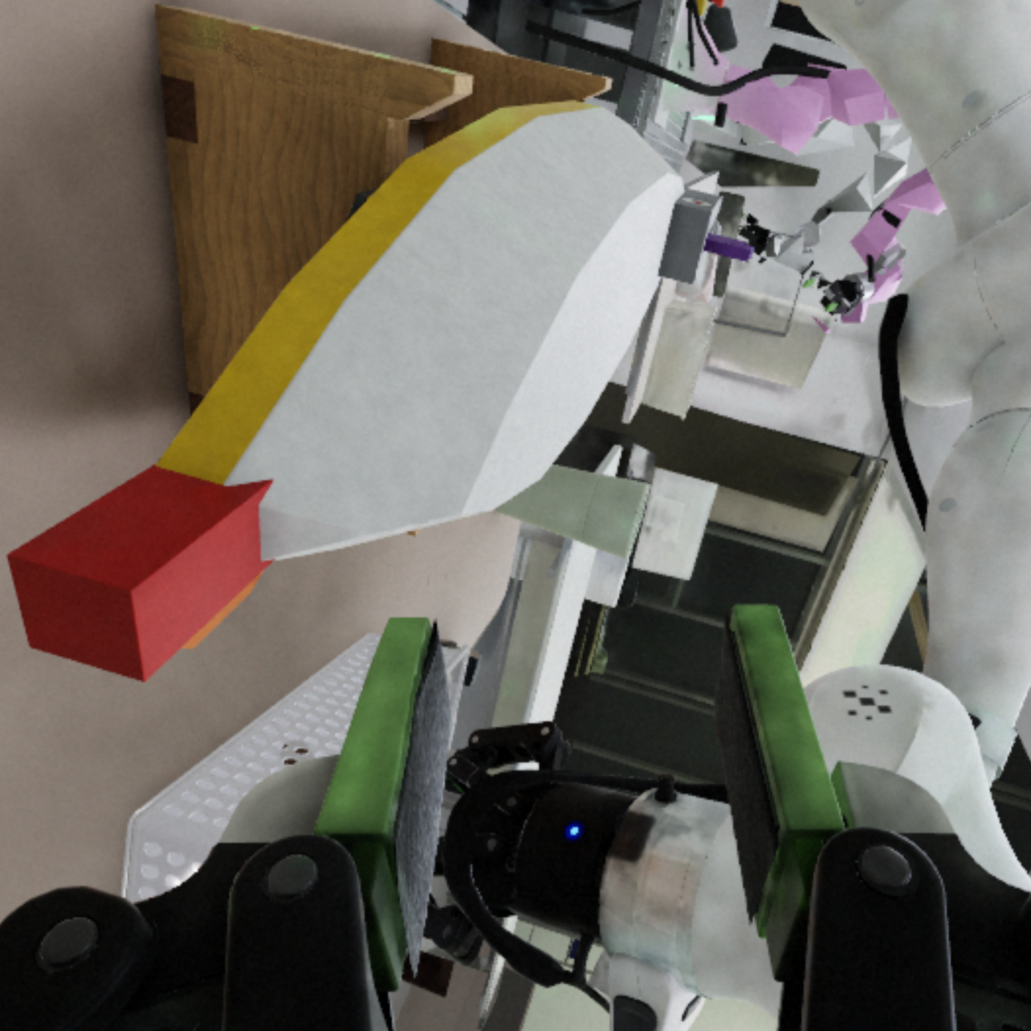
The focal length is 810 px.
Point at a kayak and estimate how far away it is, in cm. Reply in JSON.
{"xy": [512, 306], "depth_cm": 22.7}
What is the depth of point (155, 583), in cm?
13.7
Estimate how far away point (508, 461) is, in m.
0.226
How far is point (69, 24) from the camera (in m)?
0.222
